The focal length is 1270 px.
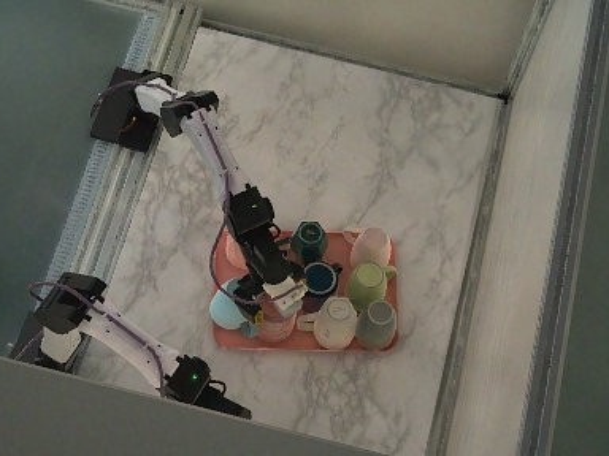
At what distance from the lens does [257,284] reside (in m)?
2.428

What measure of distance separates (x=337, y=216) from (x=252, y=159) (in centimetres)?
22.6

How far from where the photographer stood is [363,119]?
111.84 inches

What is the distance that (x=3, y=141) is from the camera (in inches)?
108.18

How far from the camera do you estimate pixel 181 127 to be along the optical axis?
2.392 m

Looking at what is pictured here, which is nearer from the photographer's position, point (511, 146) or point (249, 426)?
point (249, 426)

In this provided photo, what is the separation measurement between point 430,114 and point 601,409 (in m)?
1.060

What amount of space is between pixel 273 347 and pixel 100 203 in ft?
1.616

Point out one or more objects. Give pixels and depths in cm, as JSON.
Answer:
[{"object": "white mug", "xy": [329, 322], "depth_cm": 249.9}, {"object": "light green mug", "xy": [367, 287], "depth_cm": 254.0}, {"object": "gray mug", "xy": [368, 322], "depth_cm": 251.7}, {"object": "pale pink mug", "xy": [365, 246], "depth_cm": 258.3}, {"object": "pink tray", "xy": [297, 336], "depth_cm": 259.3}]

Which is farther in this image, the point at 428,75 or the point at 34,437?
the point at 428,75

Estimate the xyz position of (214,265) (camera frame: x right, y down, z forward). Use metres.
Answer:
(-0.186, 0.077, 2.636)

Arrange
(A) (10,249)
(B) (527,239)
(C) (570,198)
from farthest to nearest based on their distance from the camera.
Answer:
(A) (10,249), (B) (527,239), (C) (570,198)

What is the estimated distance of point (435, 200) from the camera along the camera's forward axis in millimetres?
2762

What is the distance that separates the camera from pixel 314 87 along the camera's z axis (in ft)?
9.411

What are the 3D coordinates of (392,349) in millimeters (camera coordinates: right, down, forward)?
(179, 246, 2585)

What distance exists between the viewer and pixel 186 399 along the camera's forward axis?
2143 mm

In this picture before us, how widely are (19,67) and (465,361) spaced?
1180 millimetres

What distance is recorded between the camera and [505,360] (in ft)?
6.663
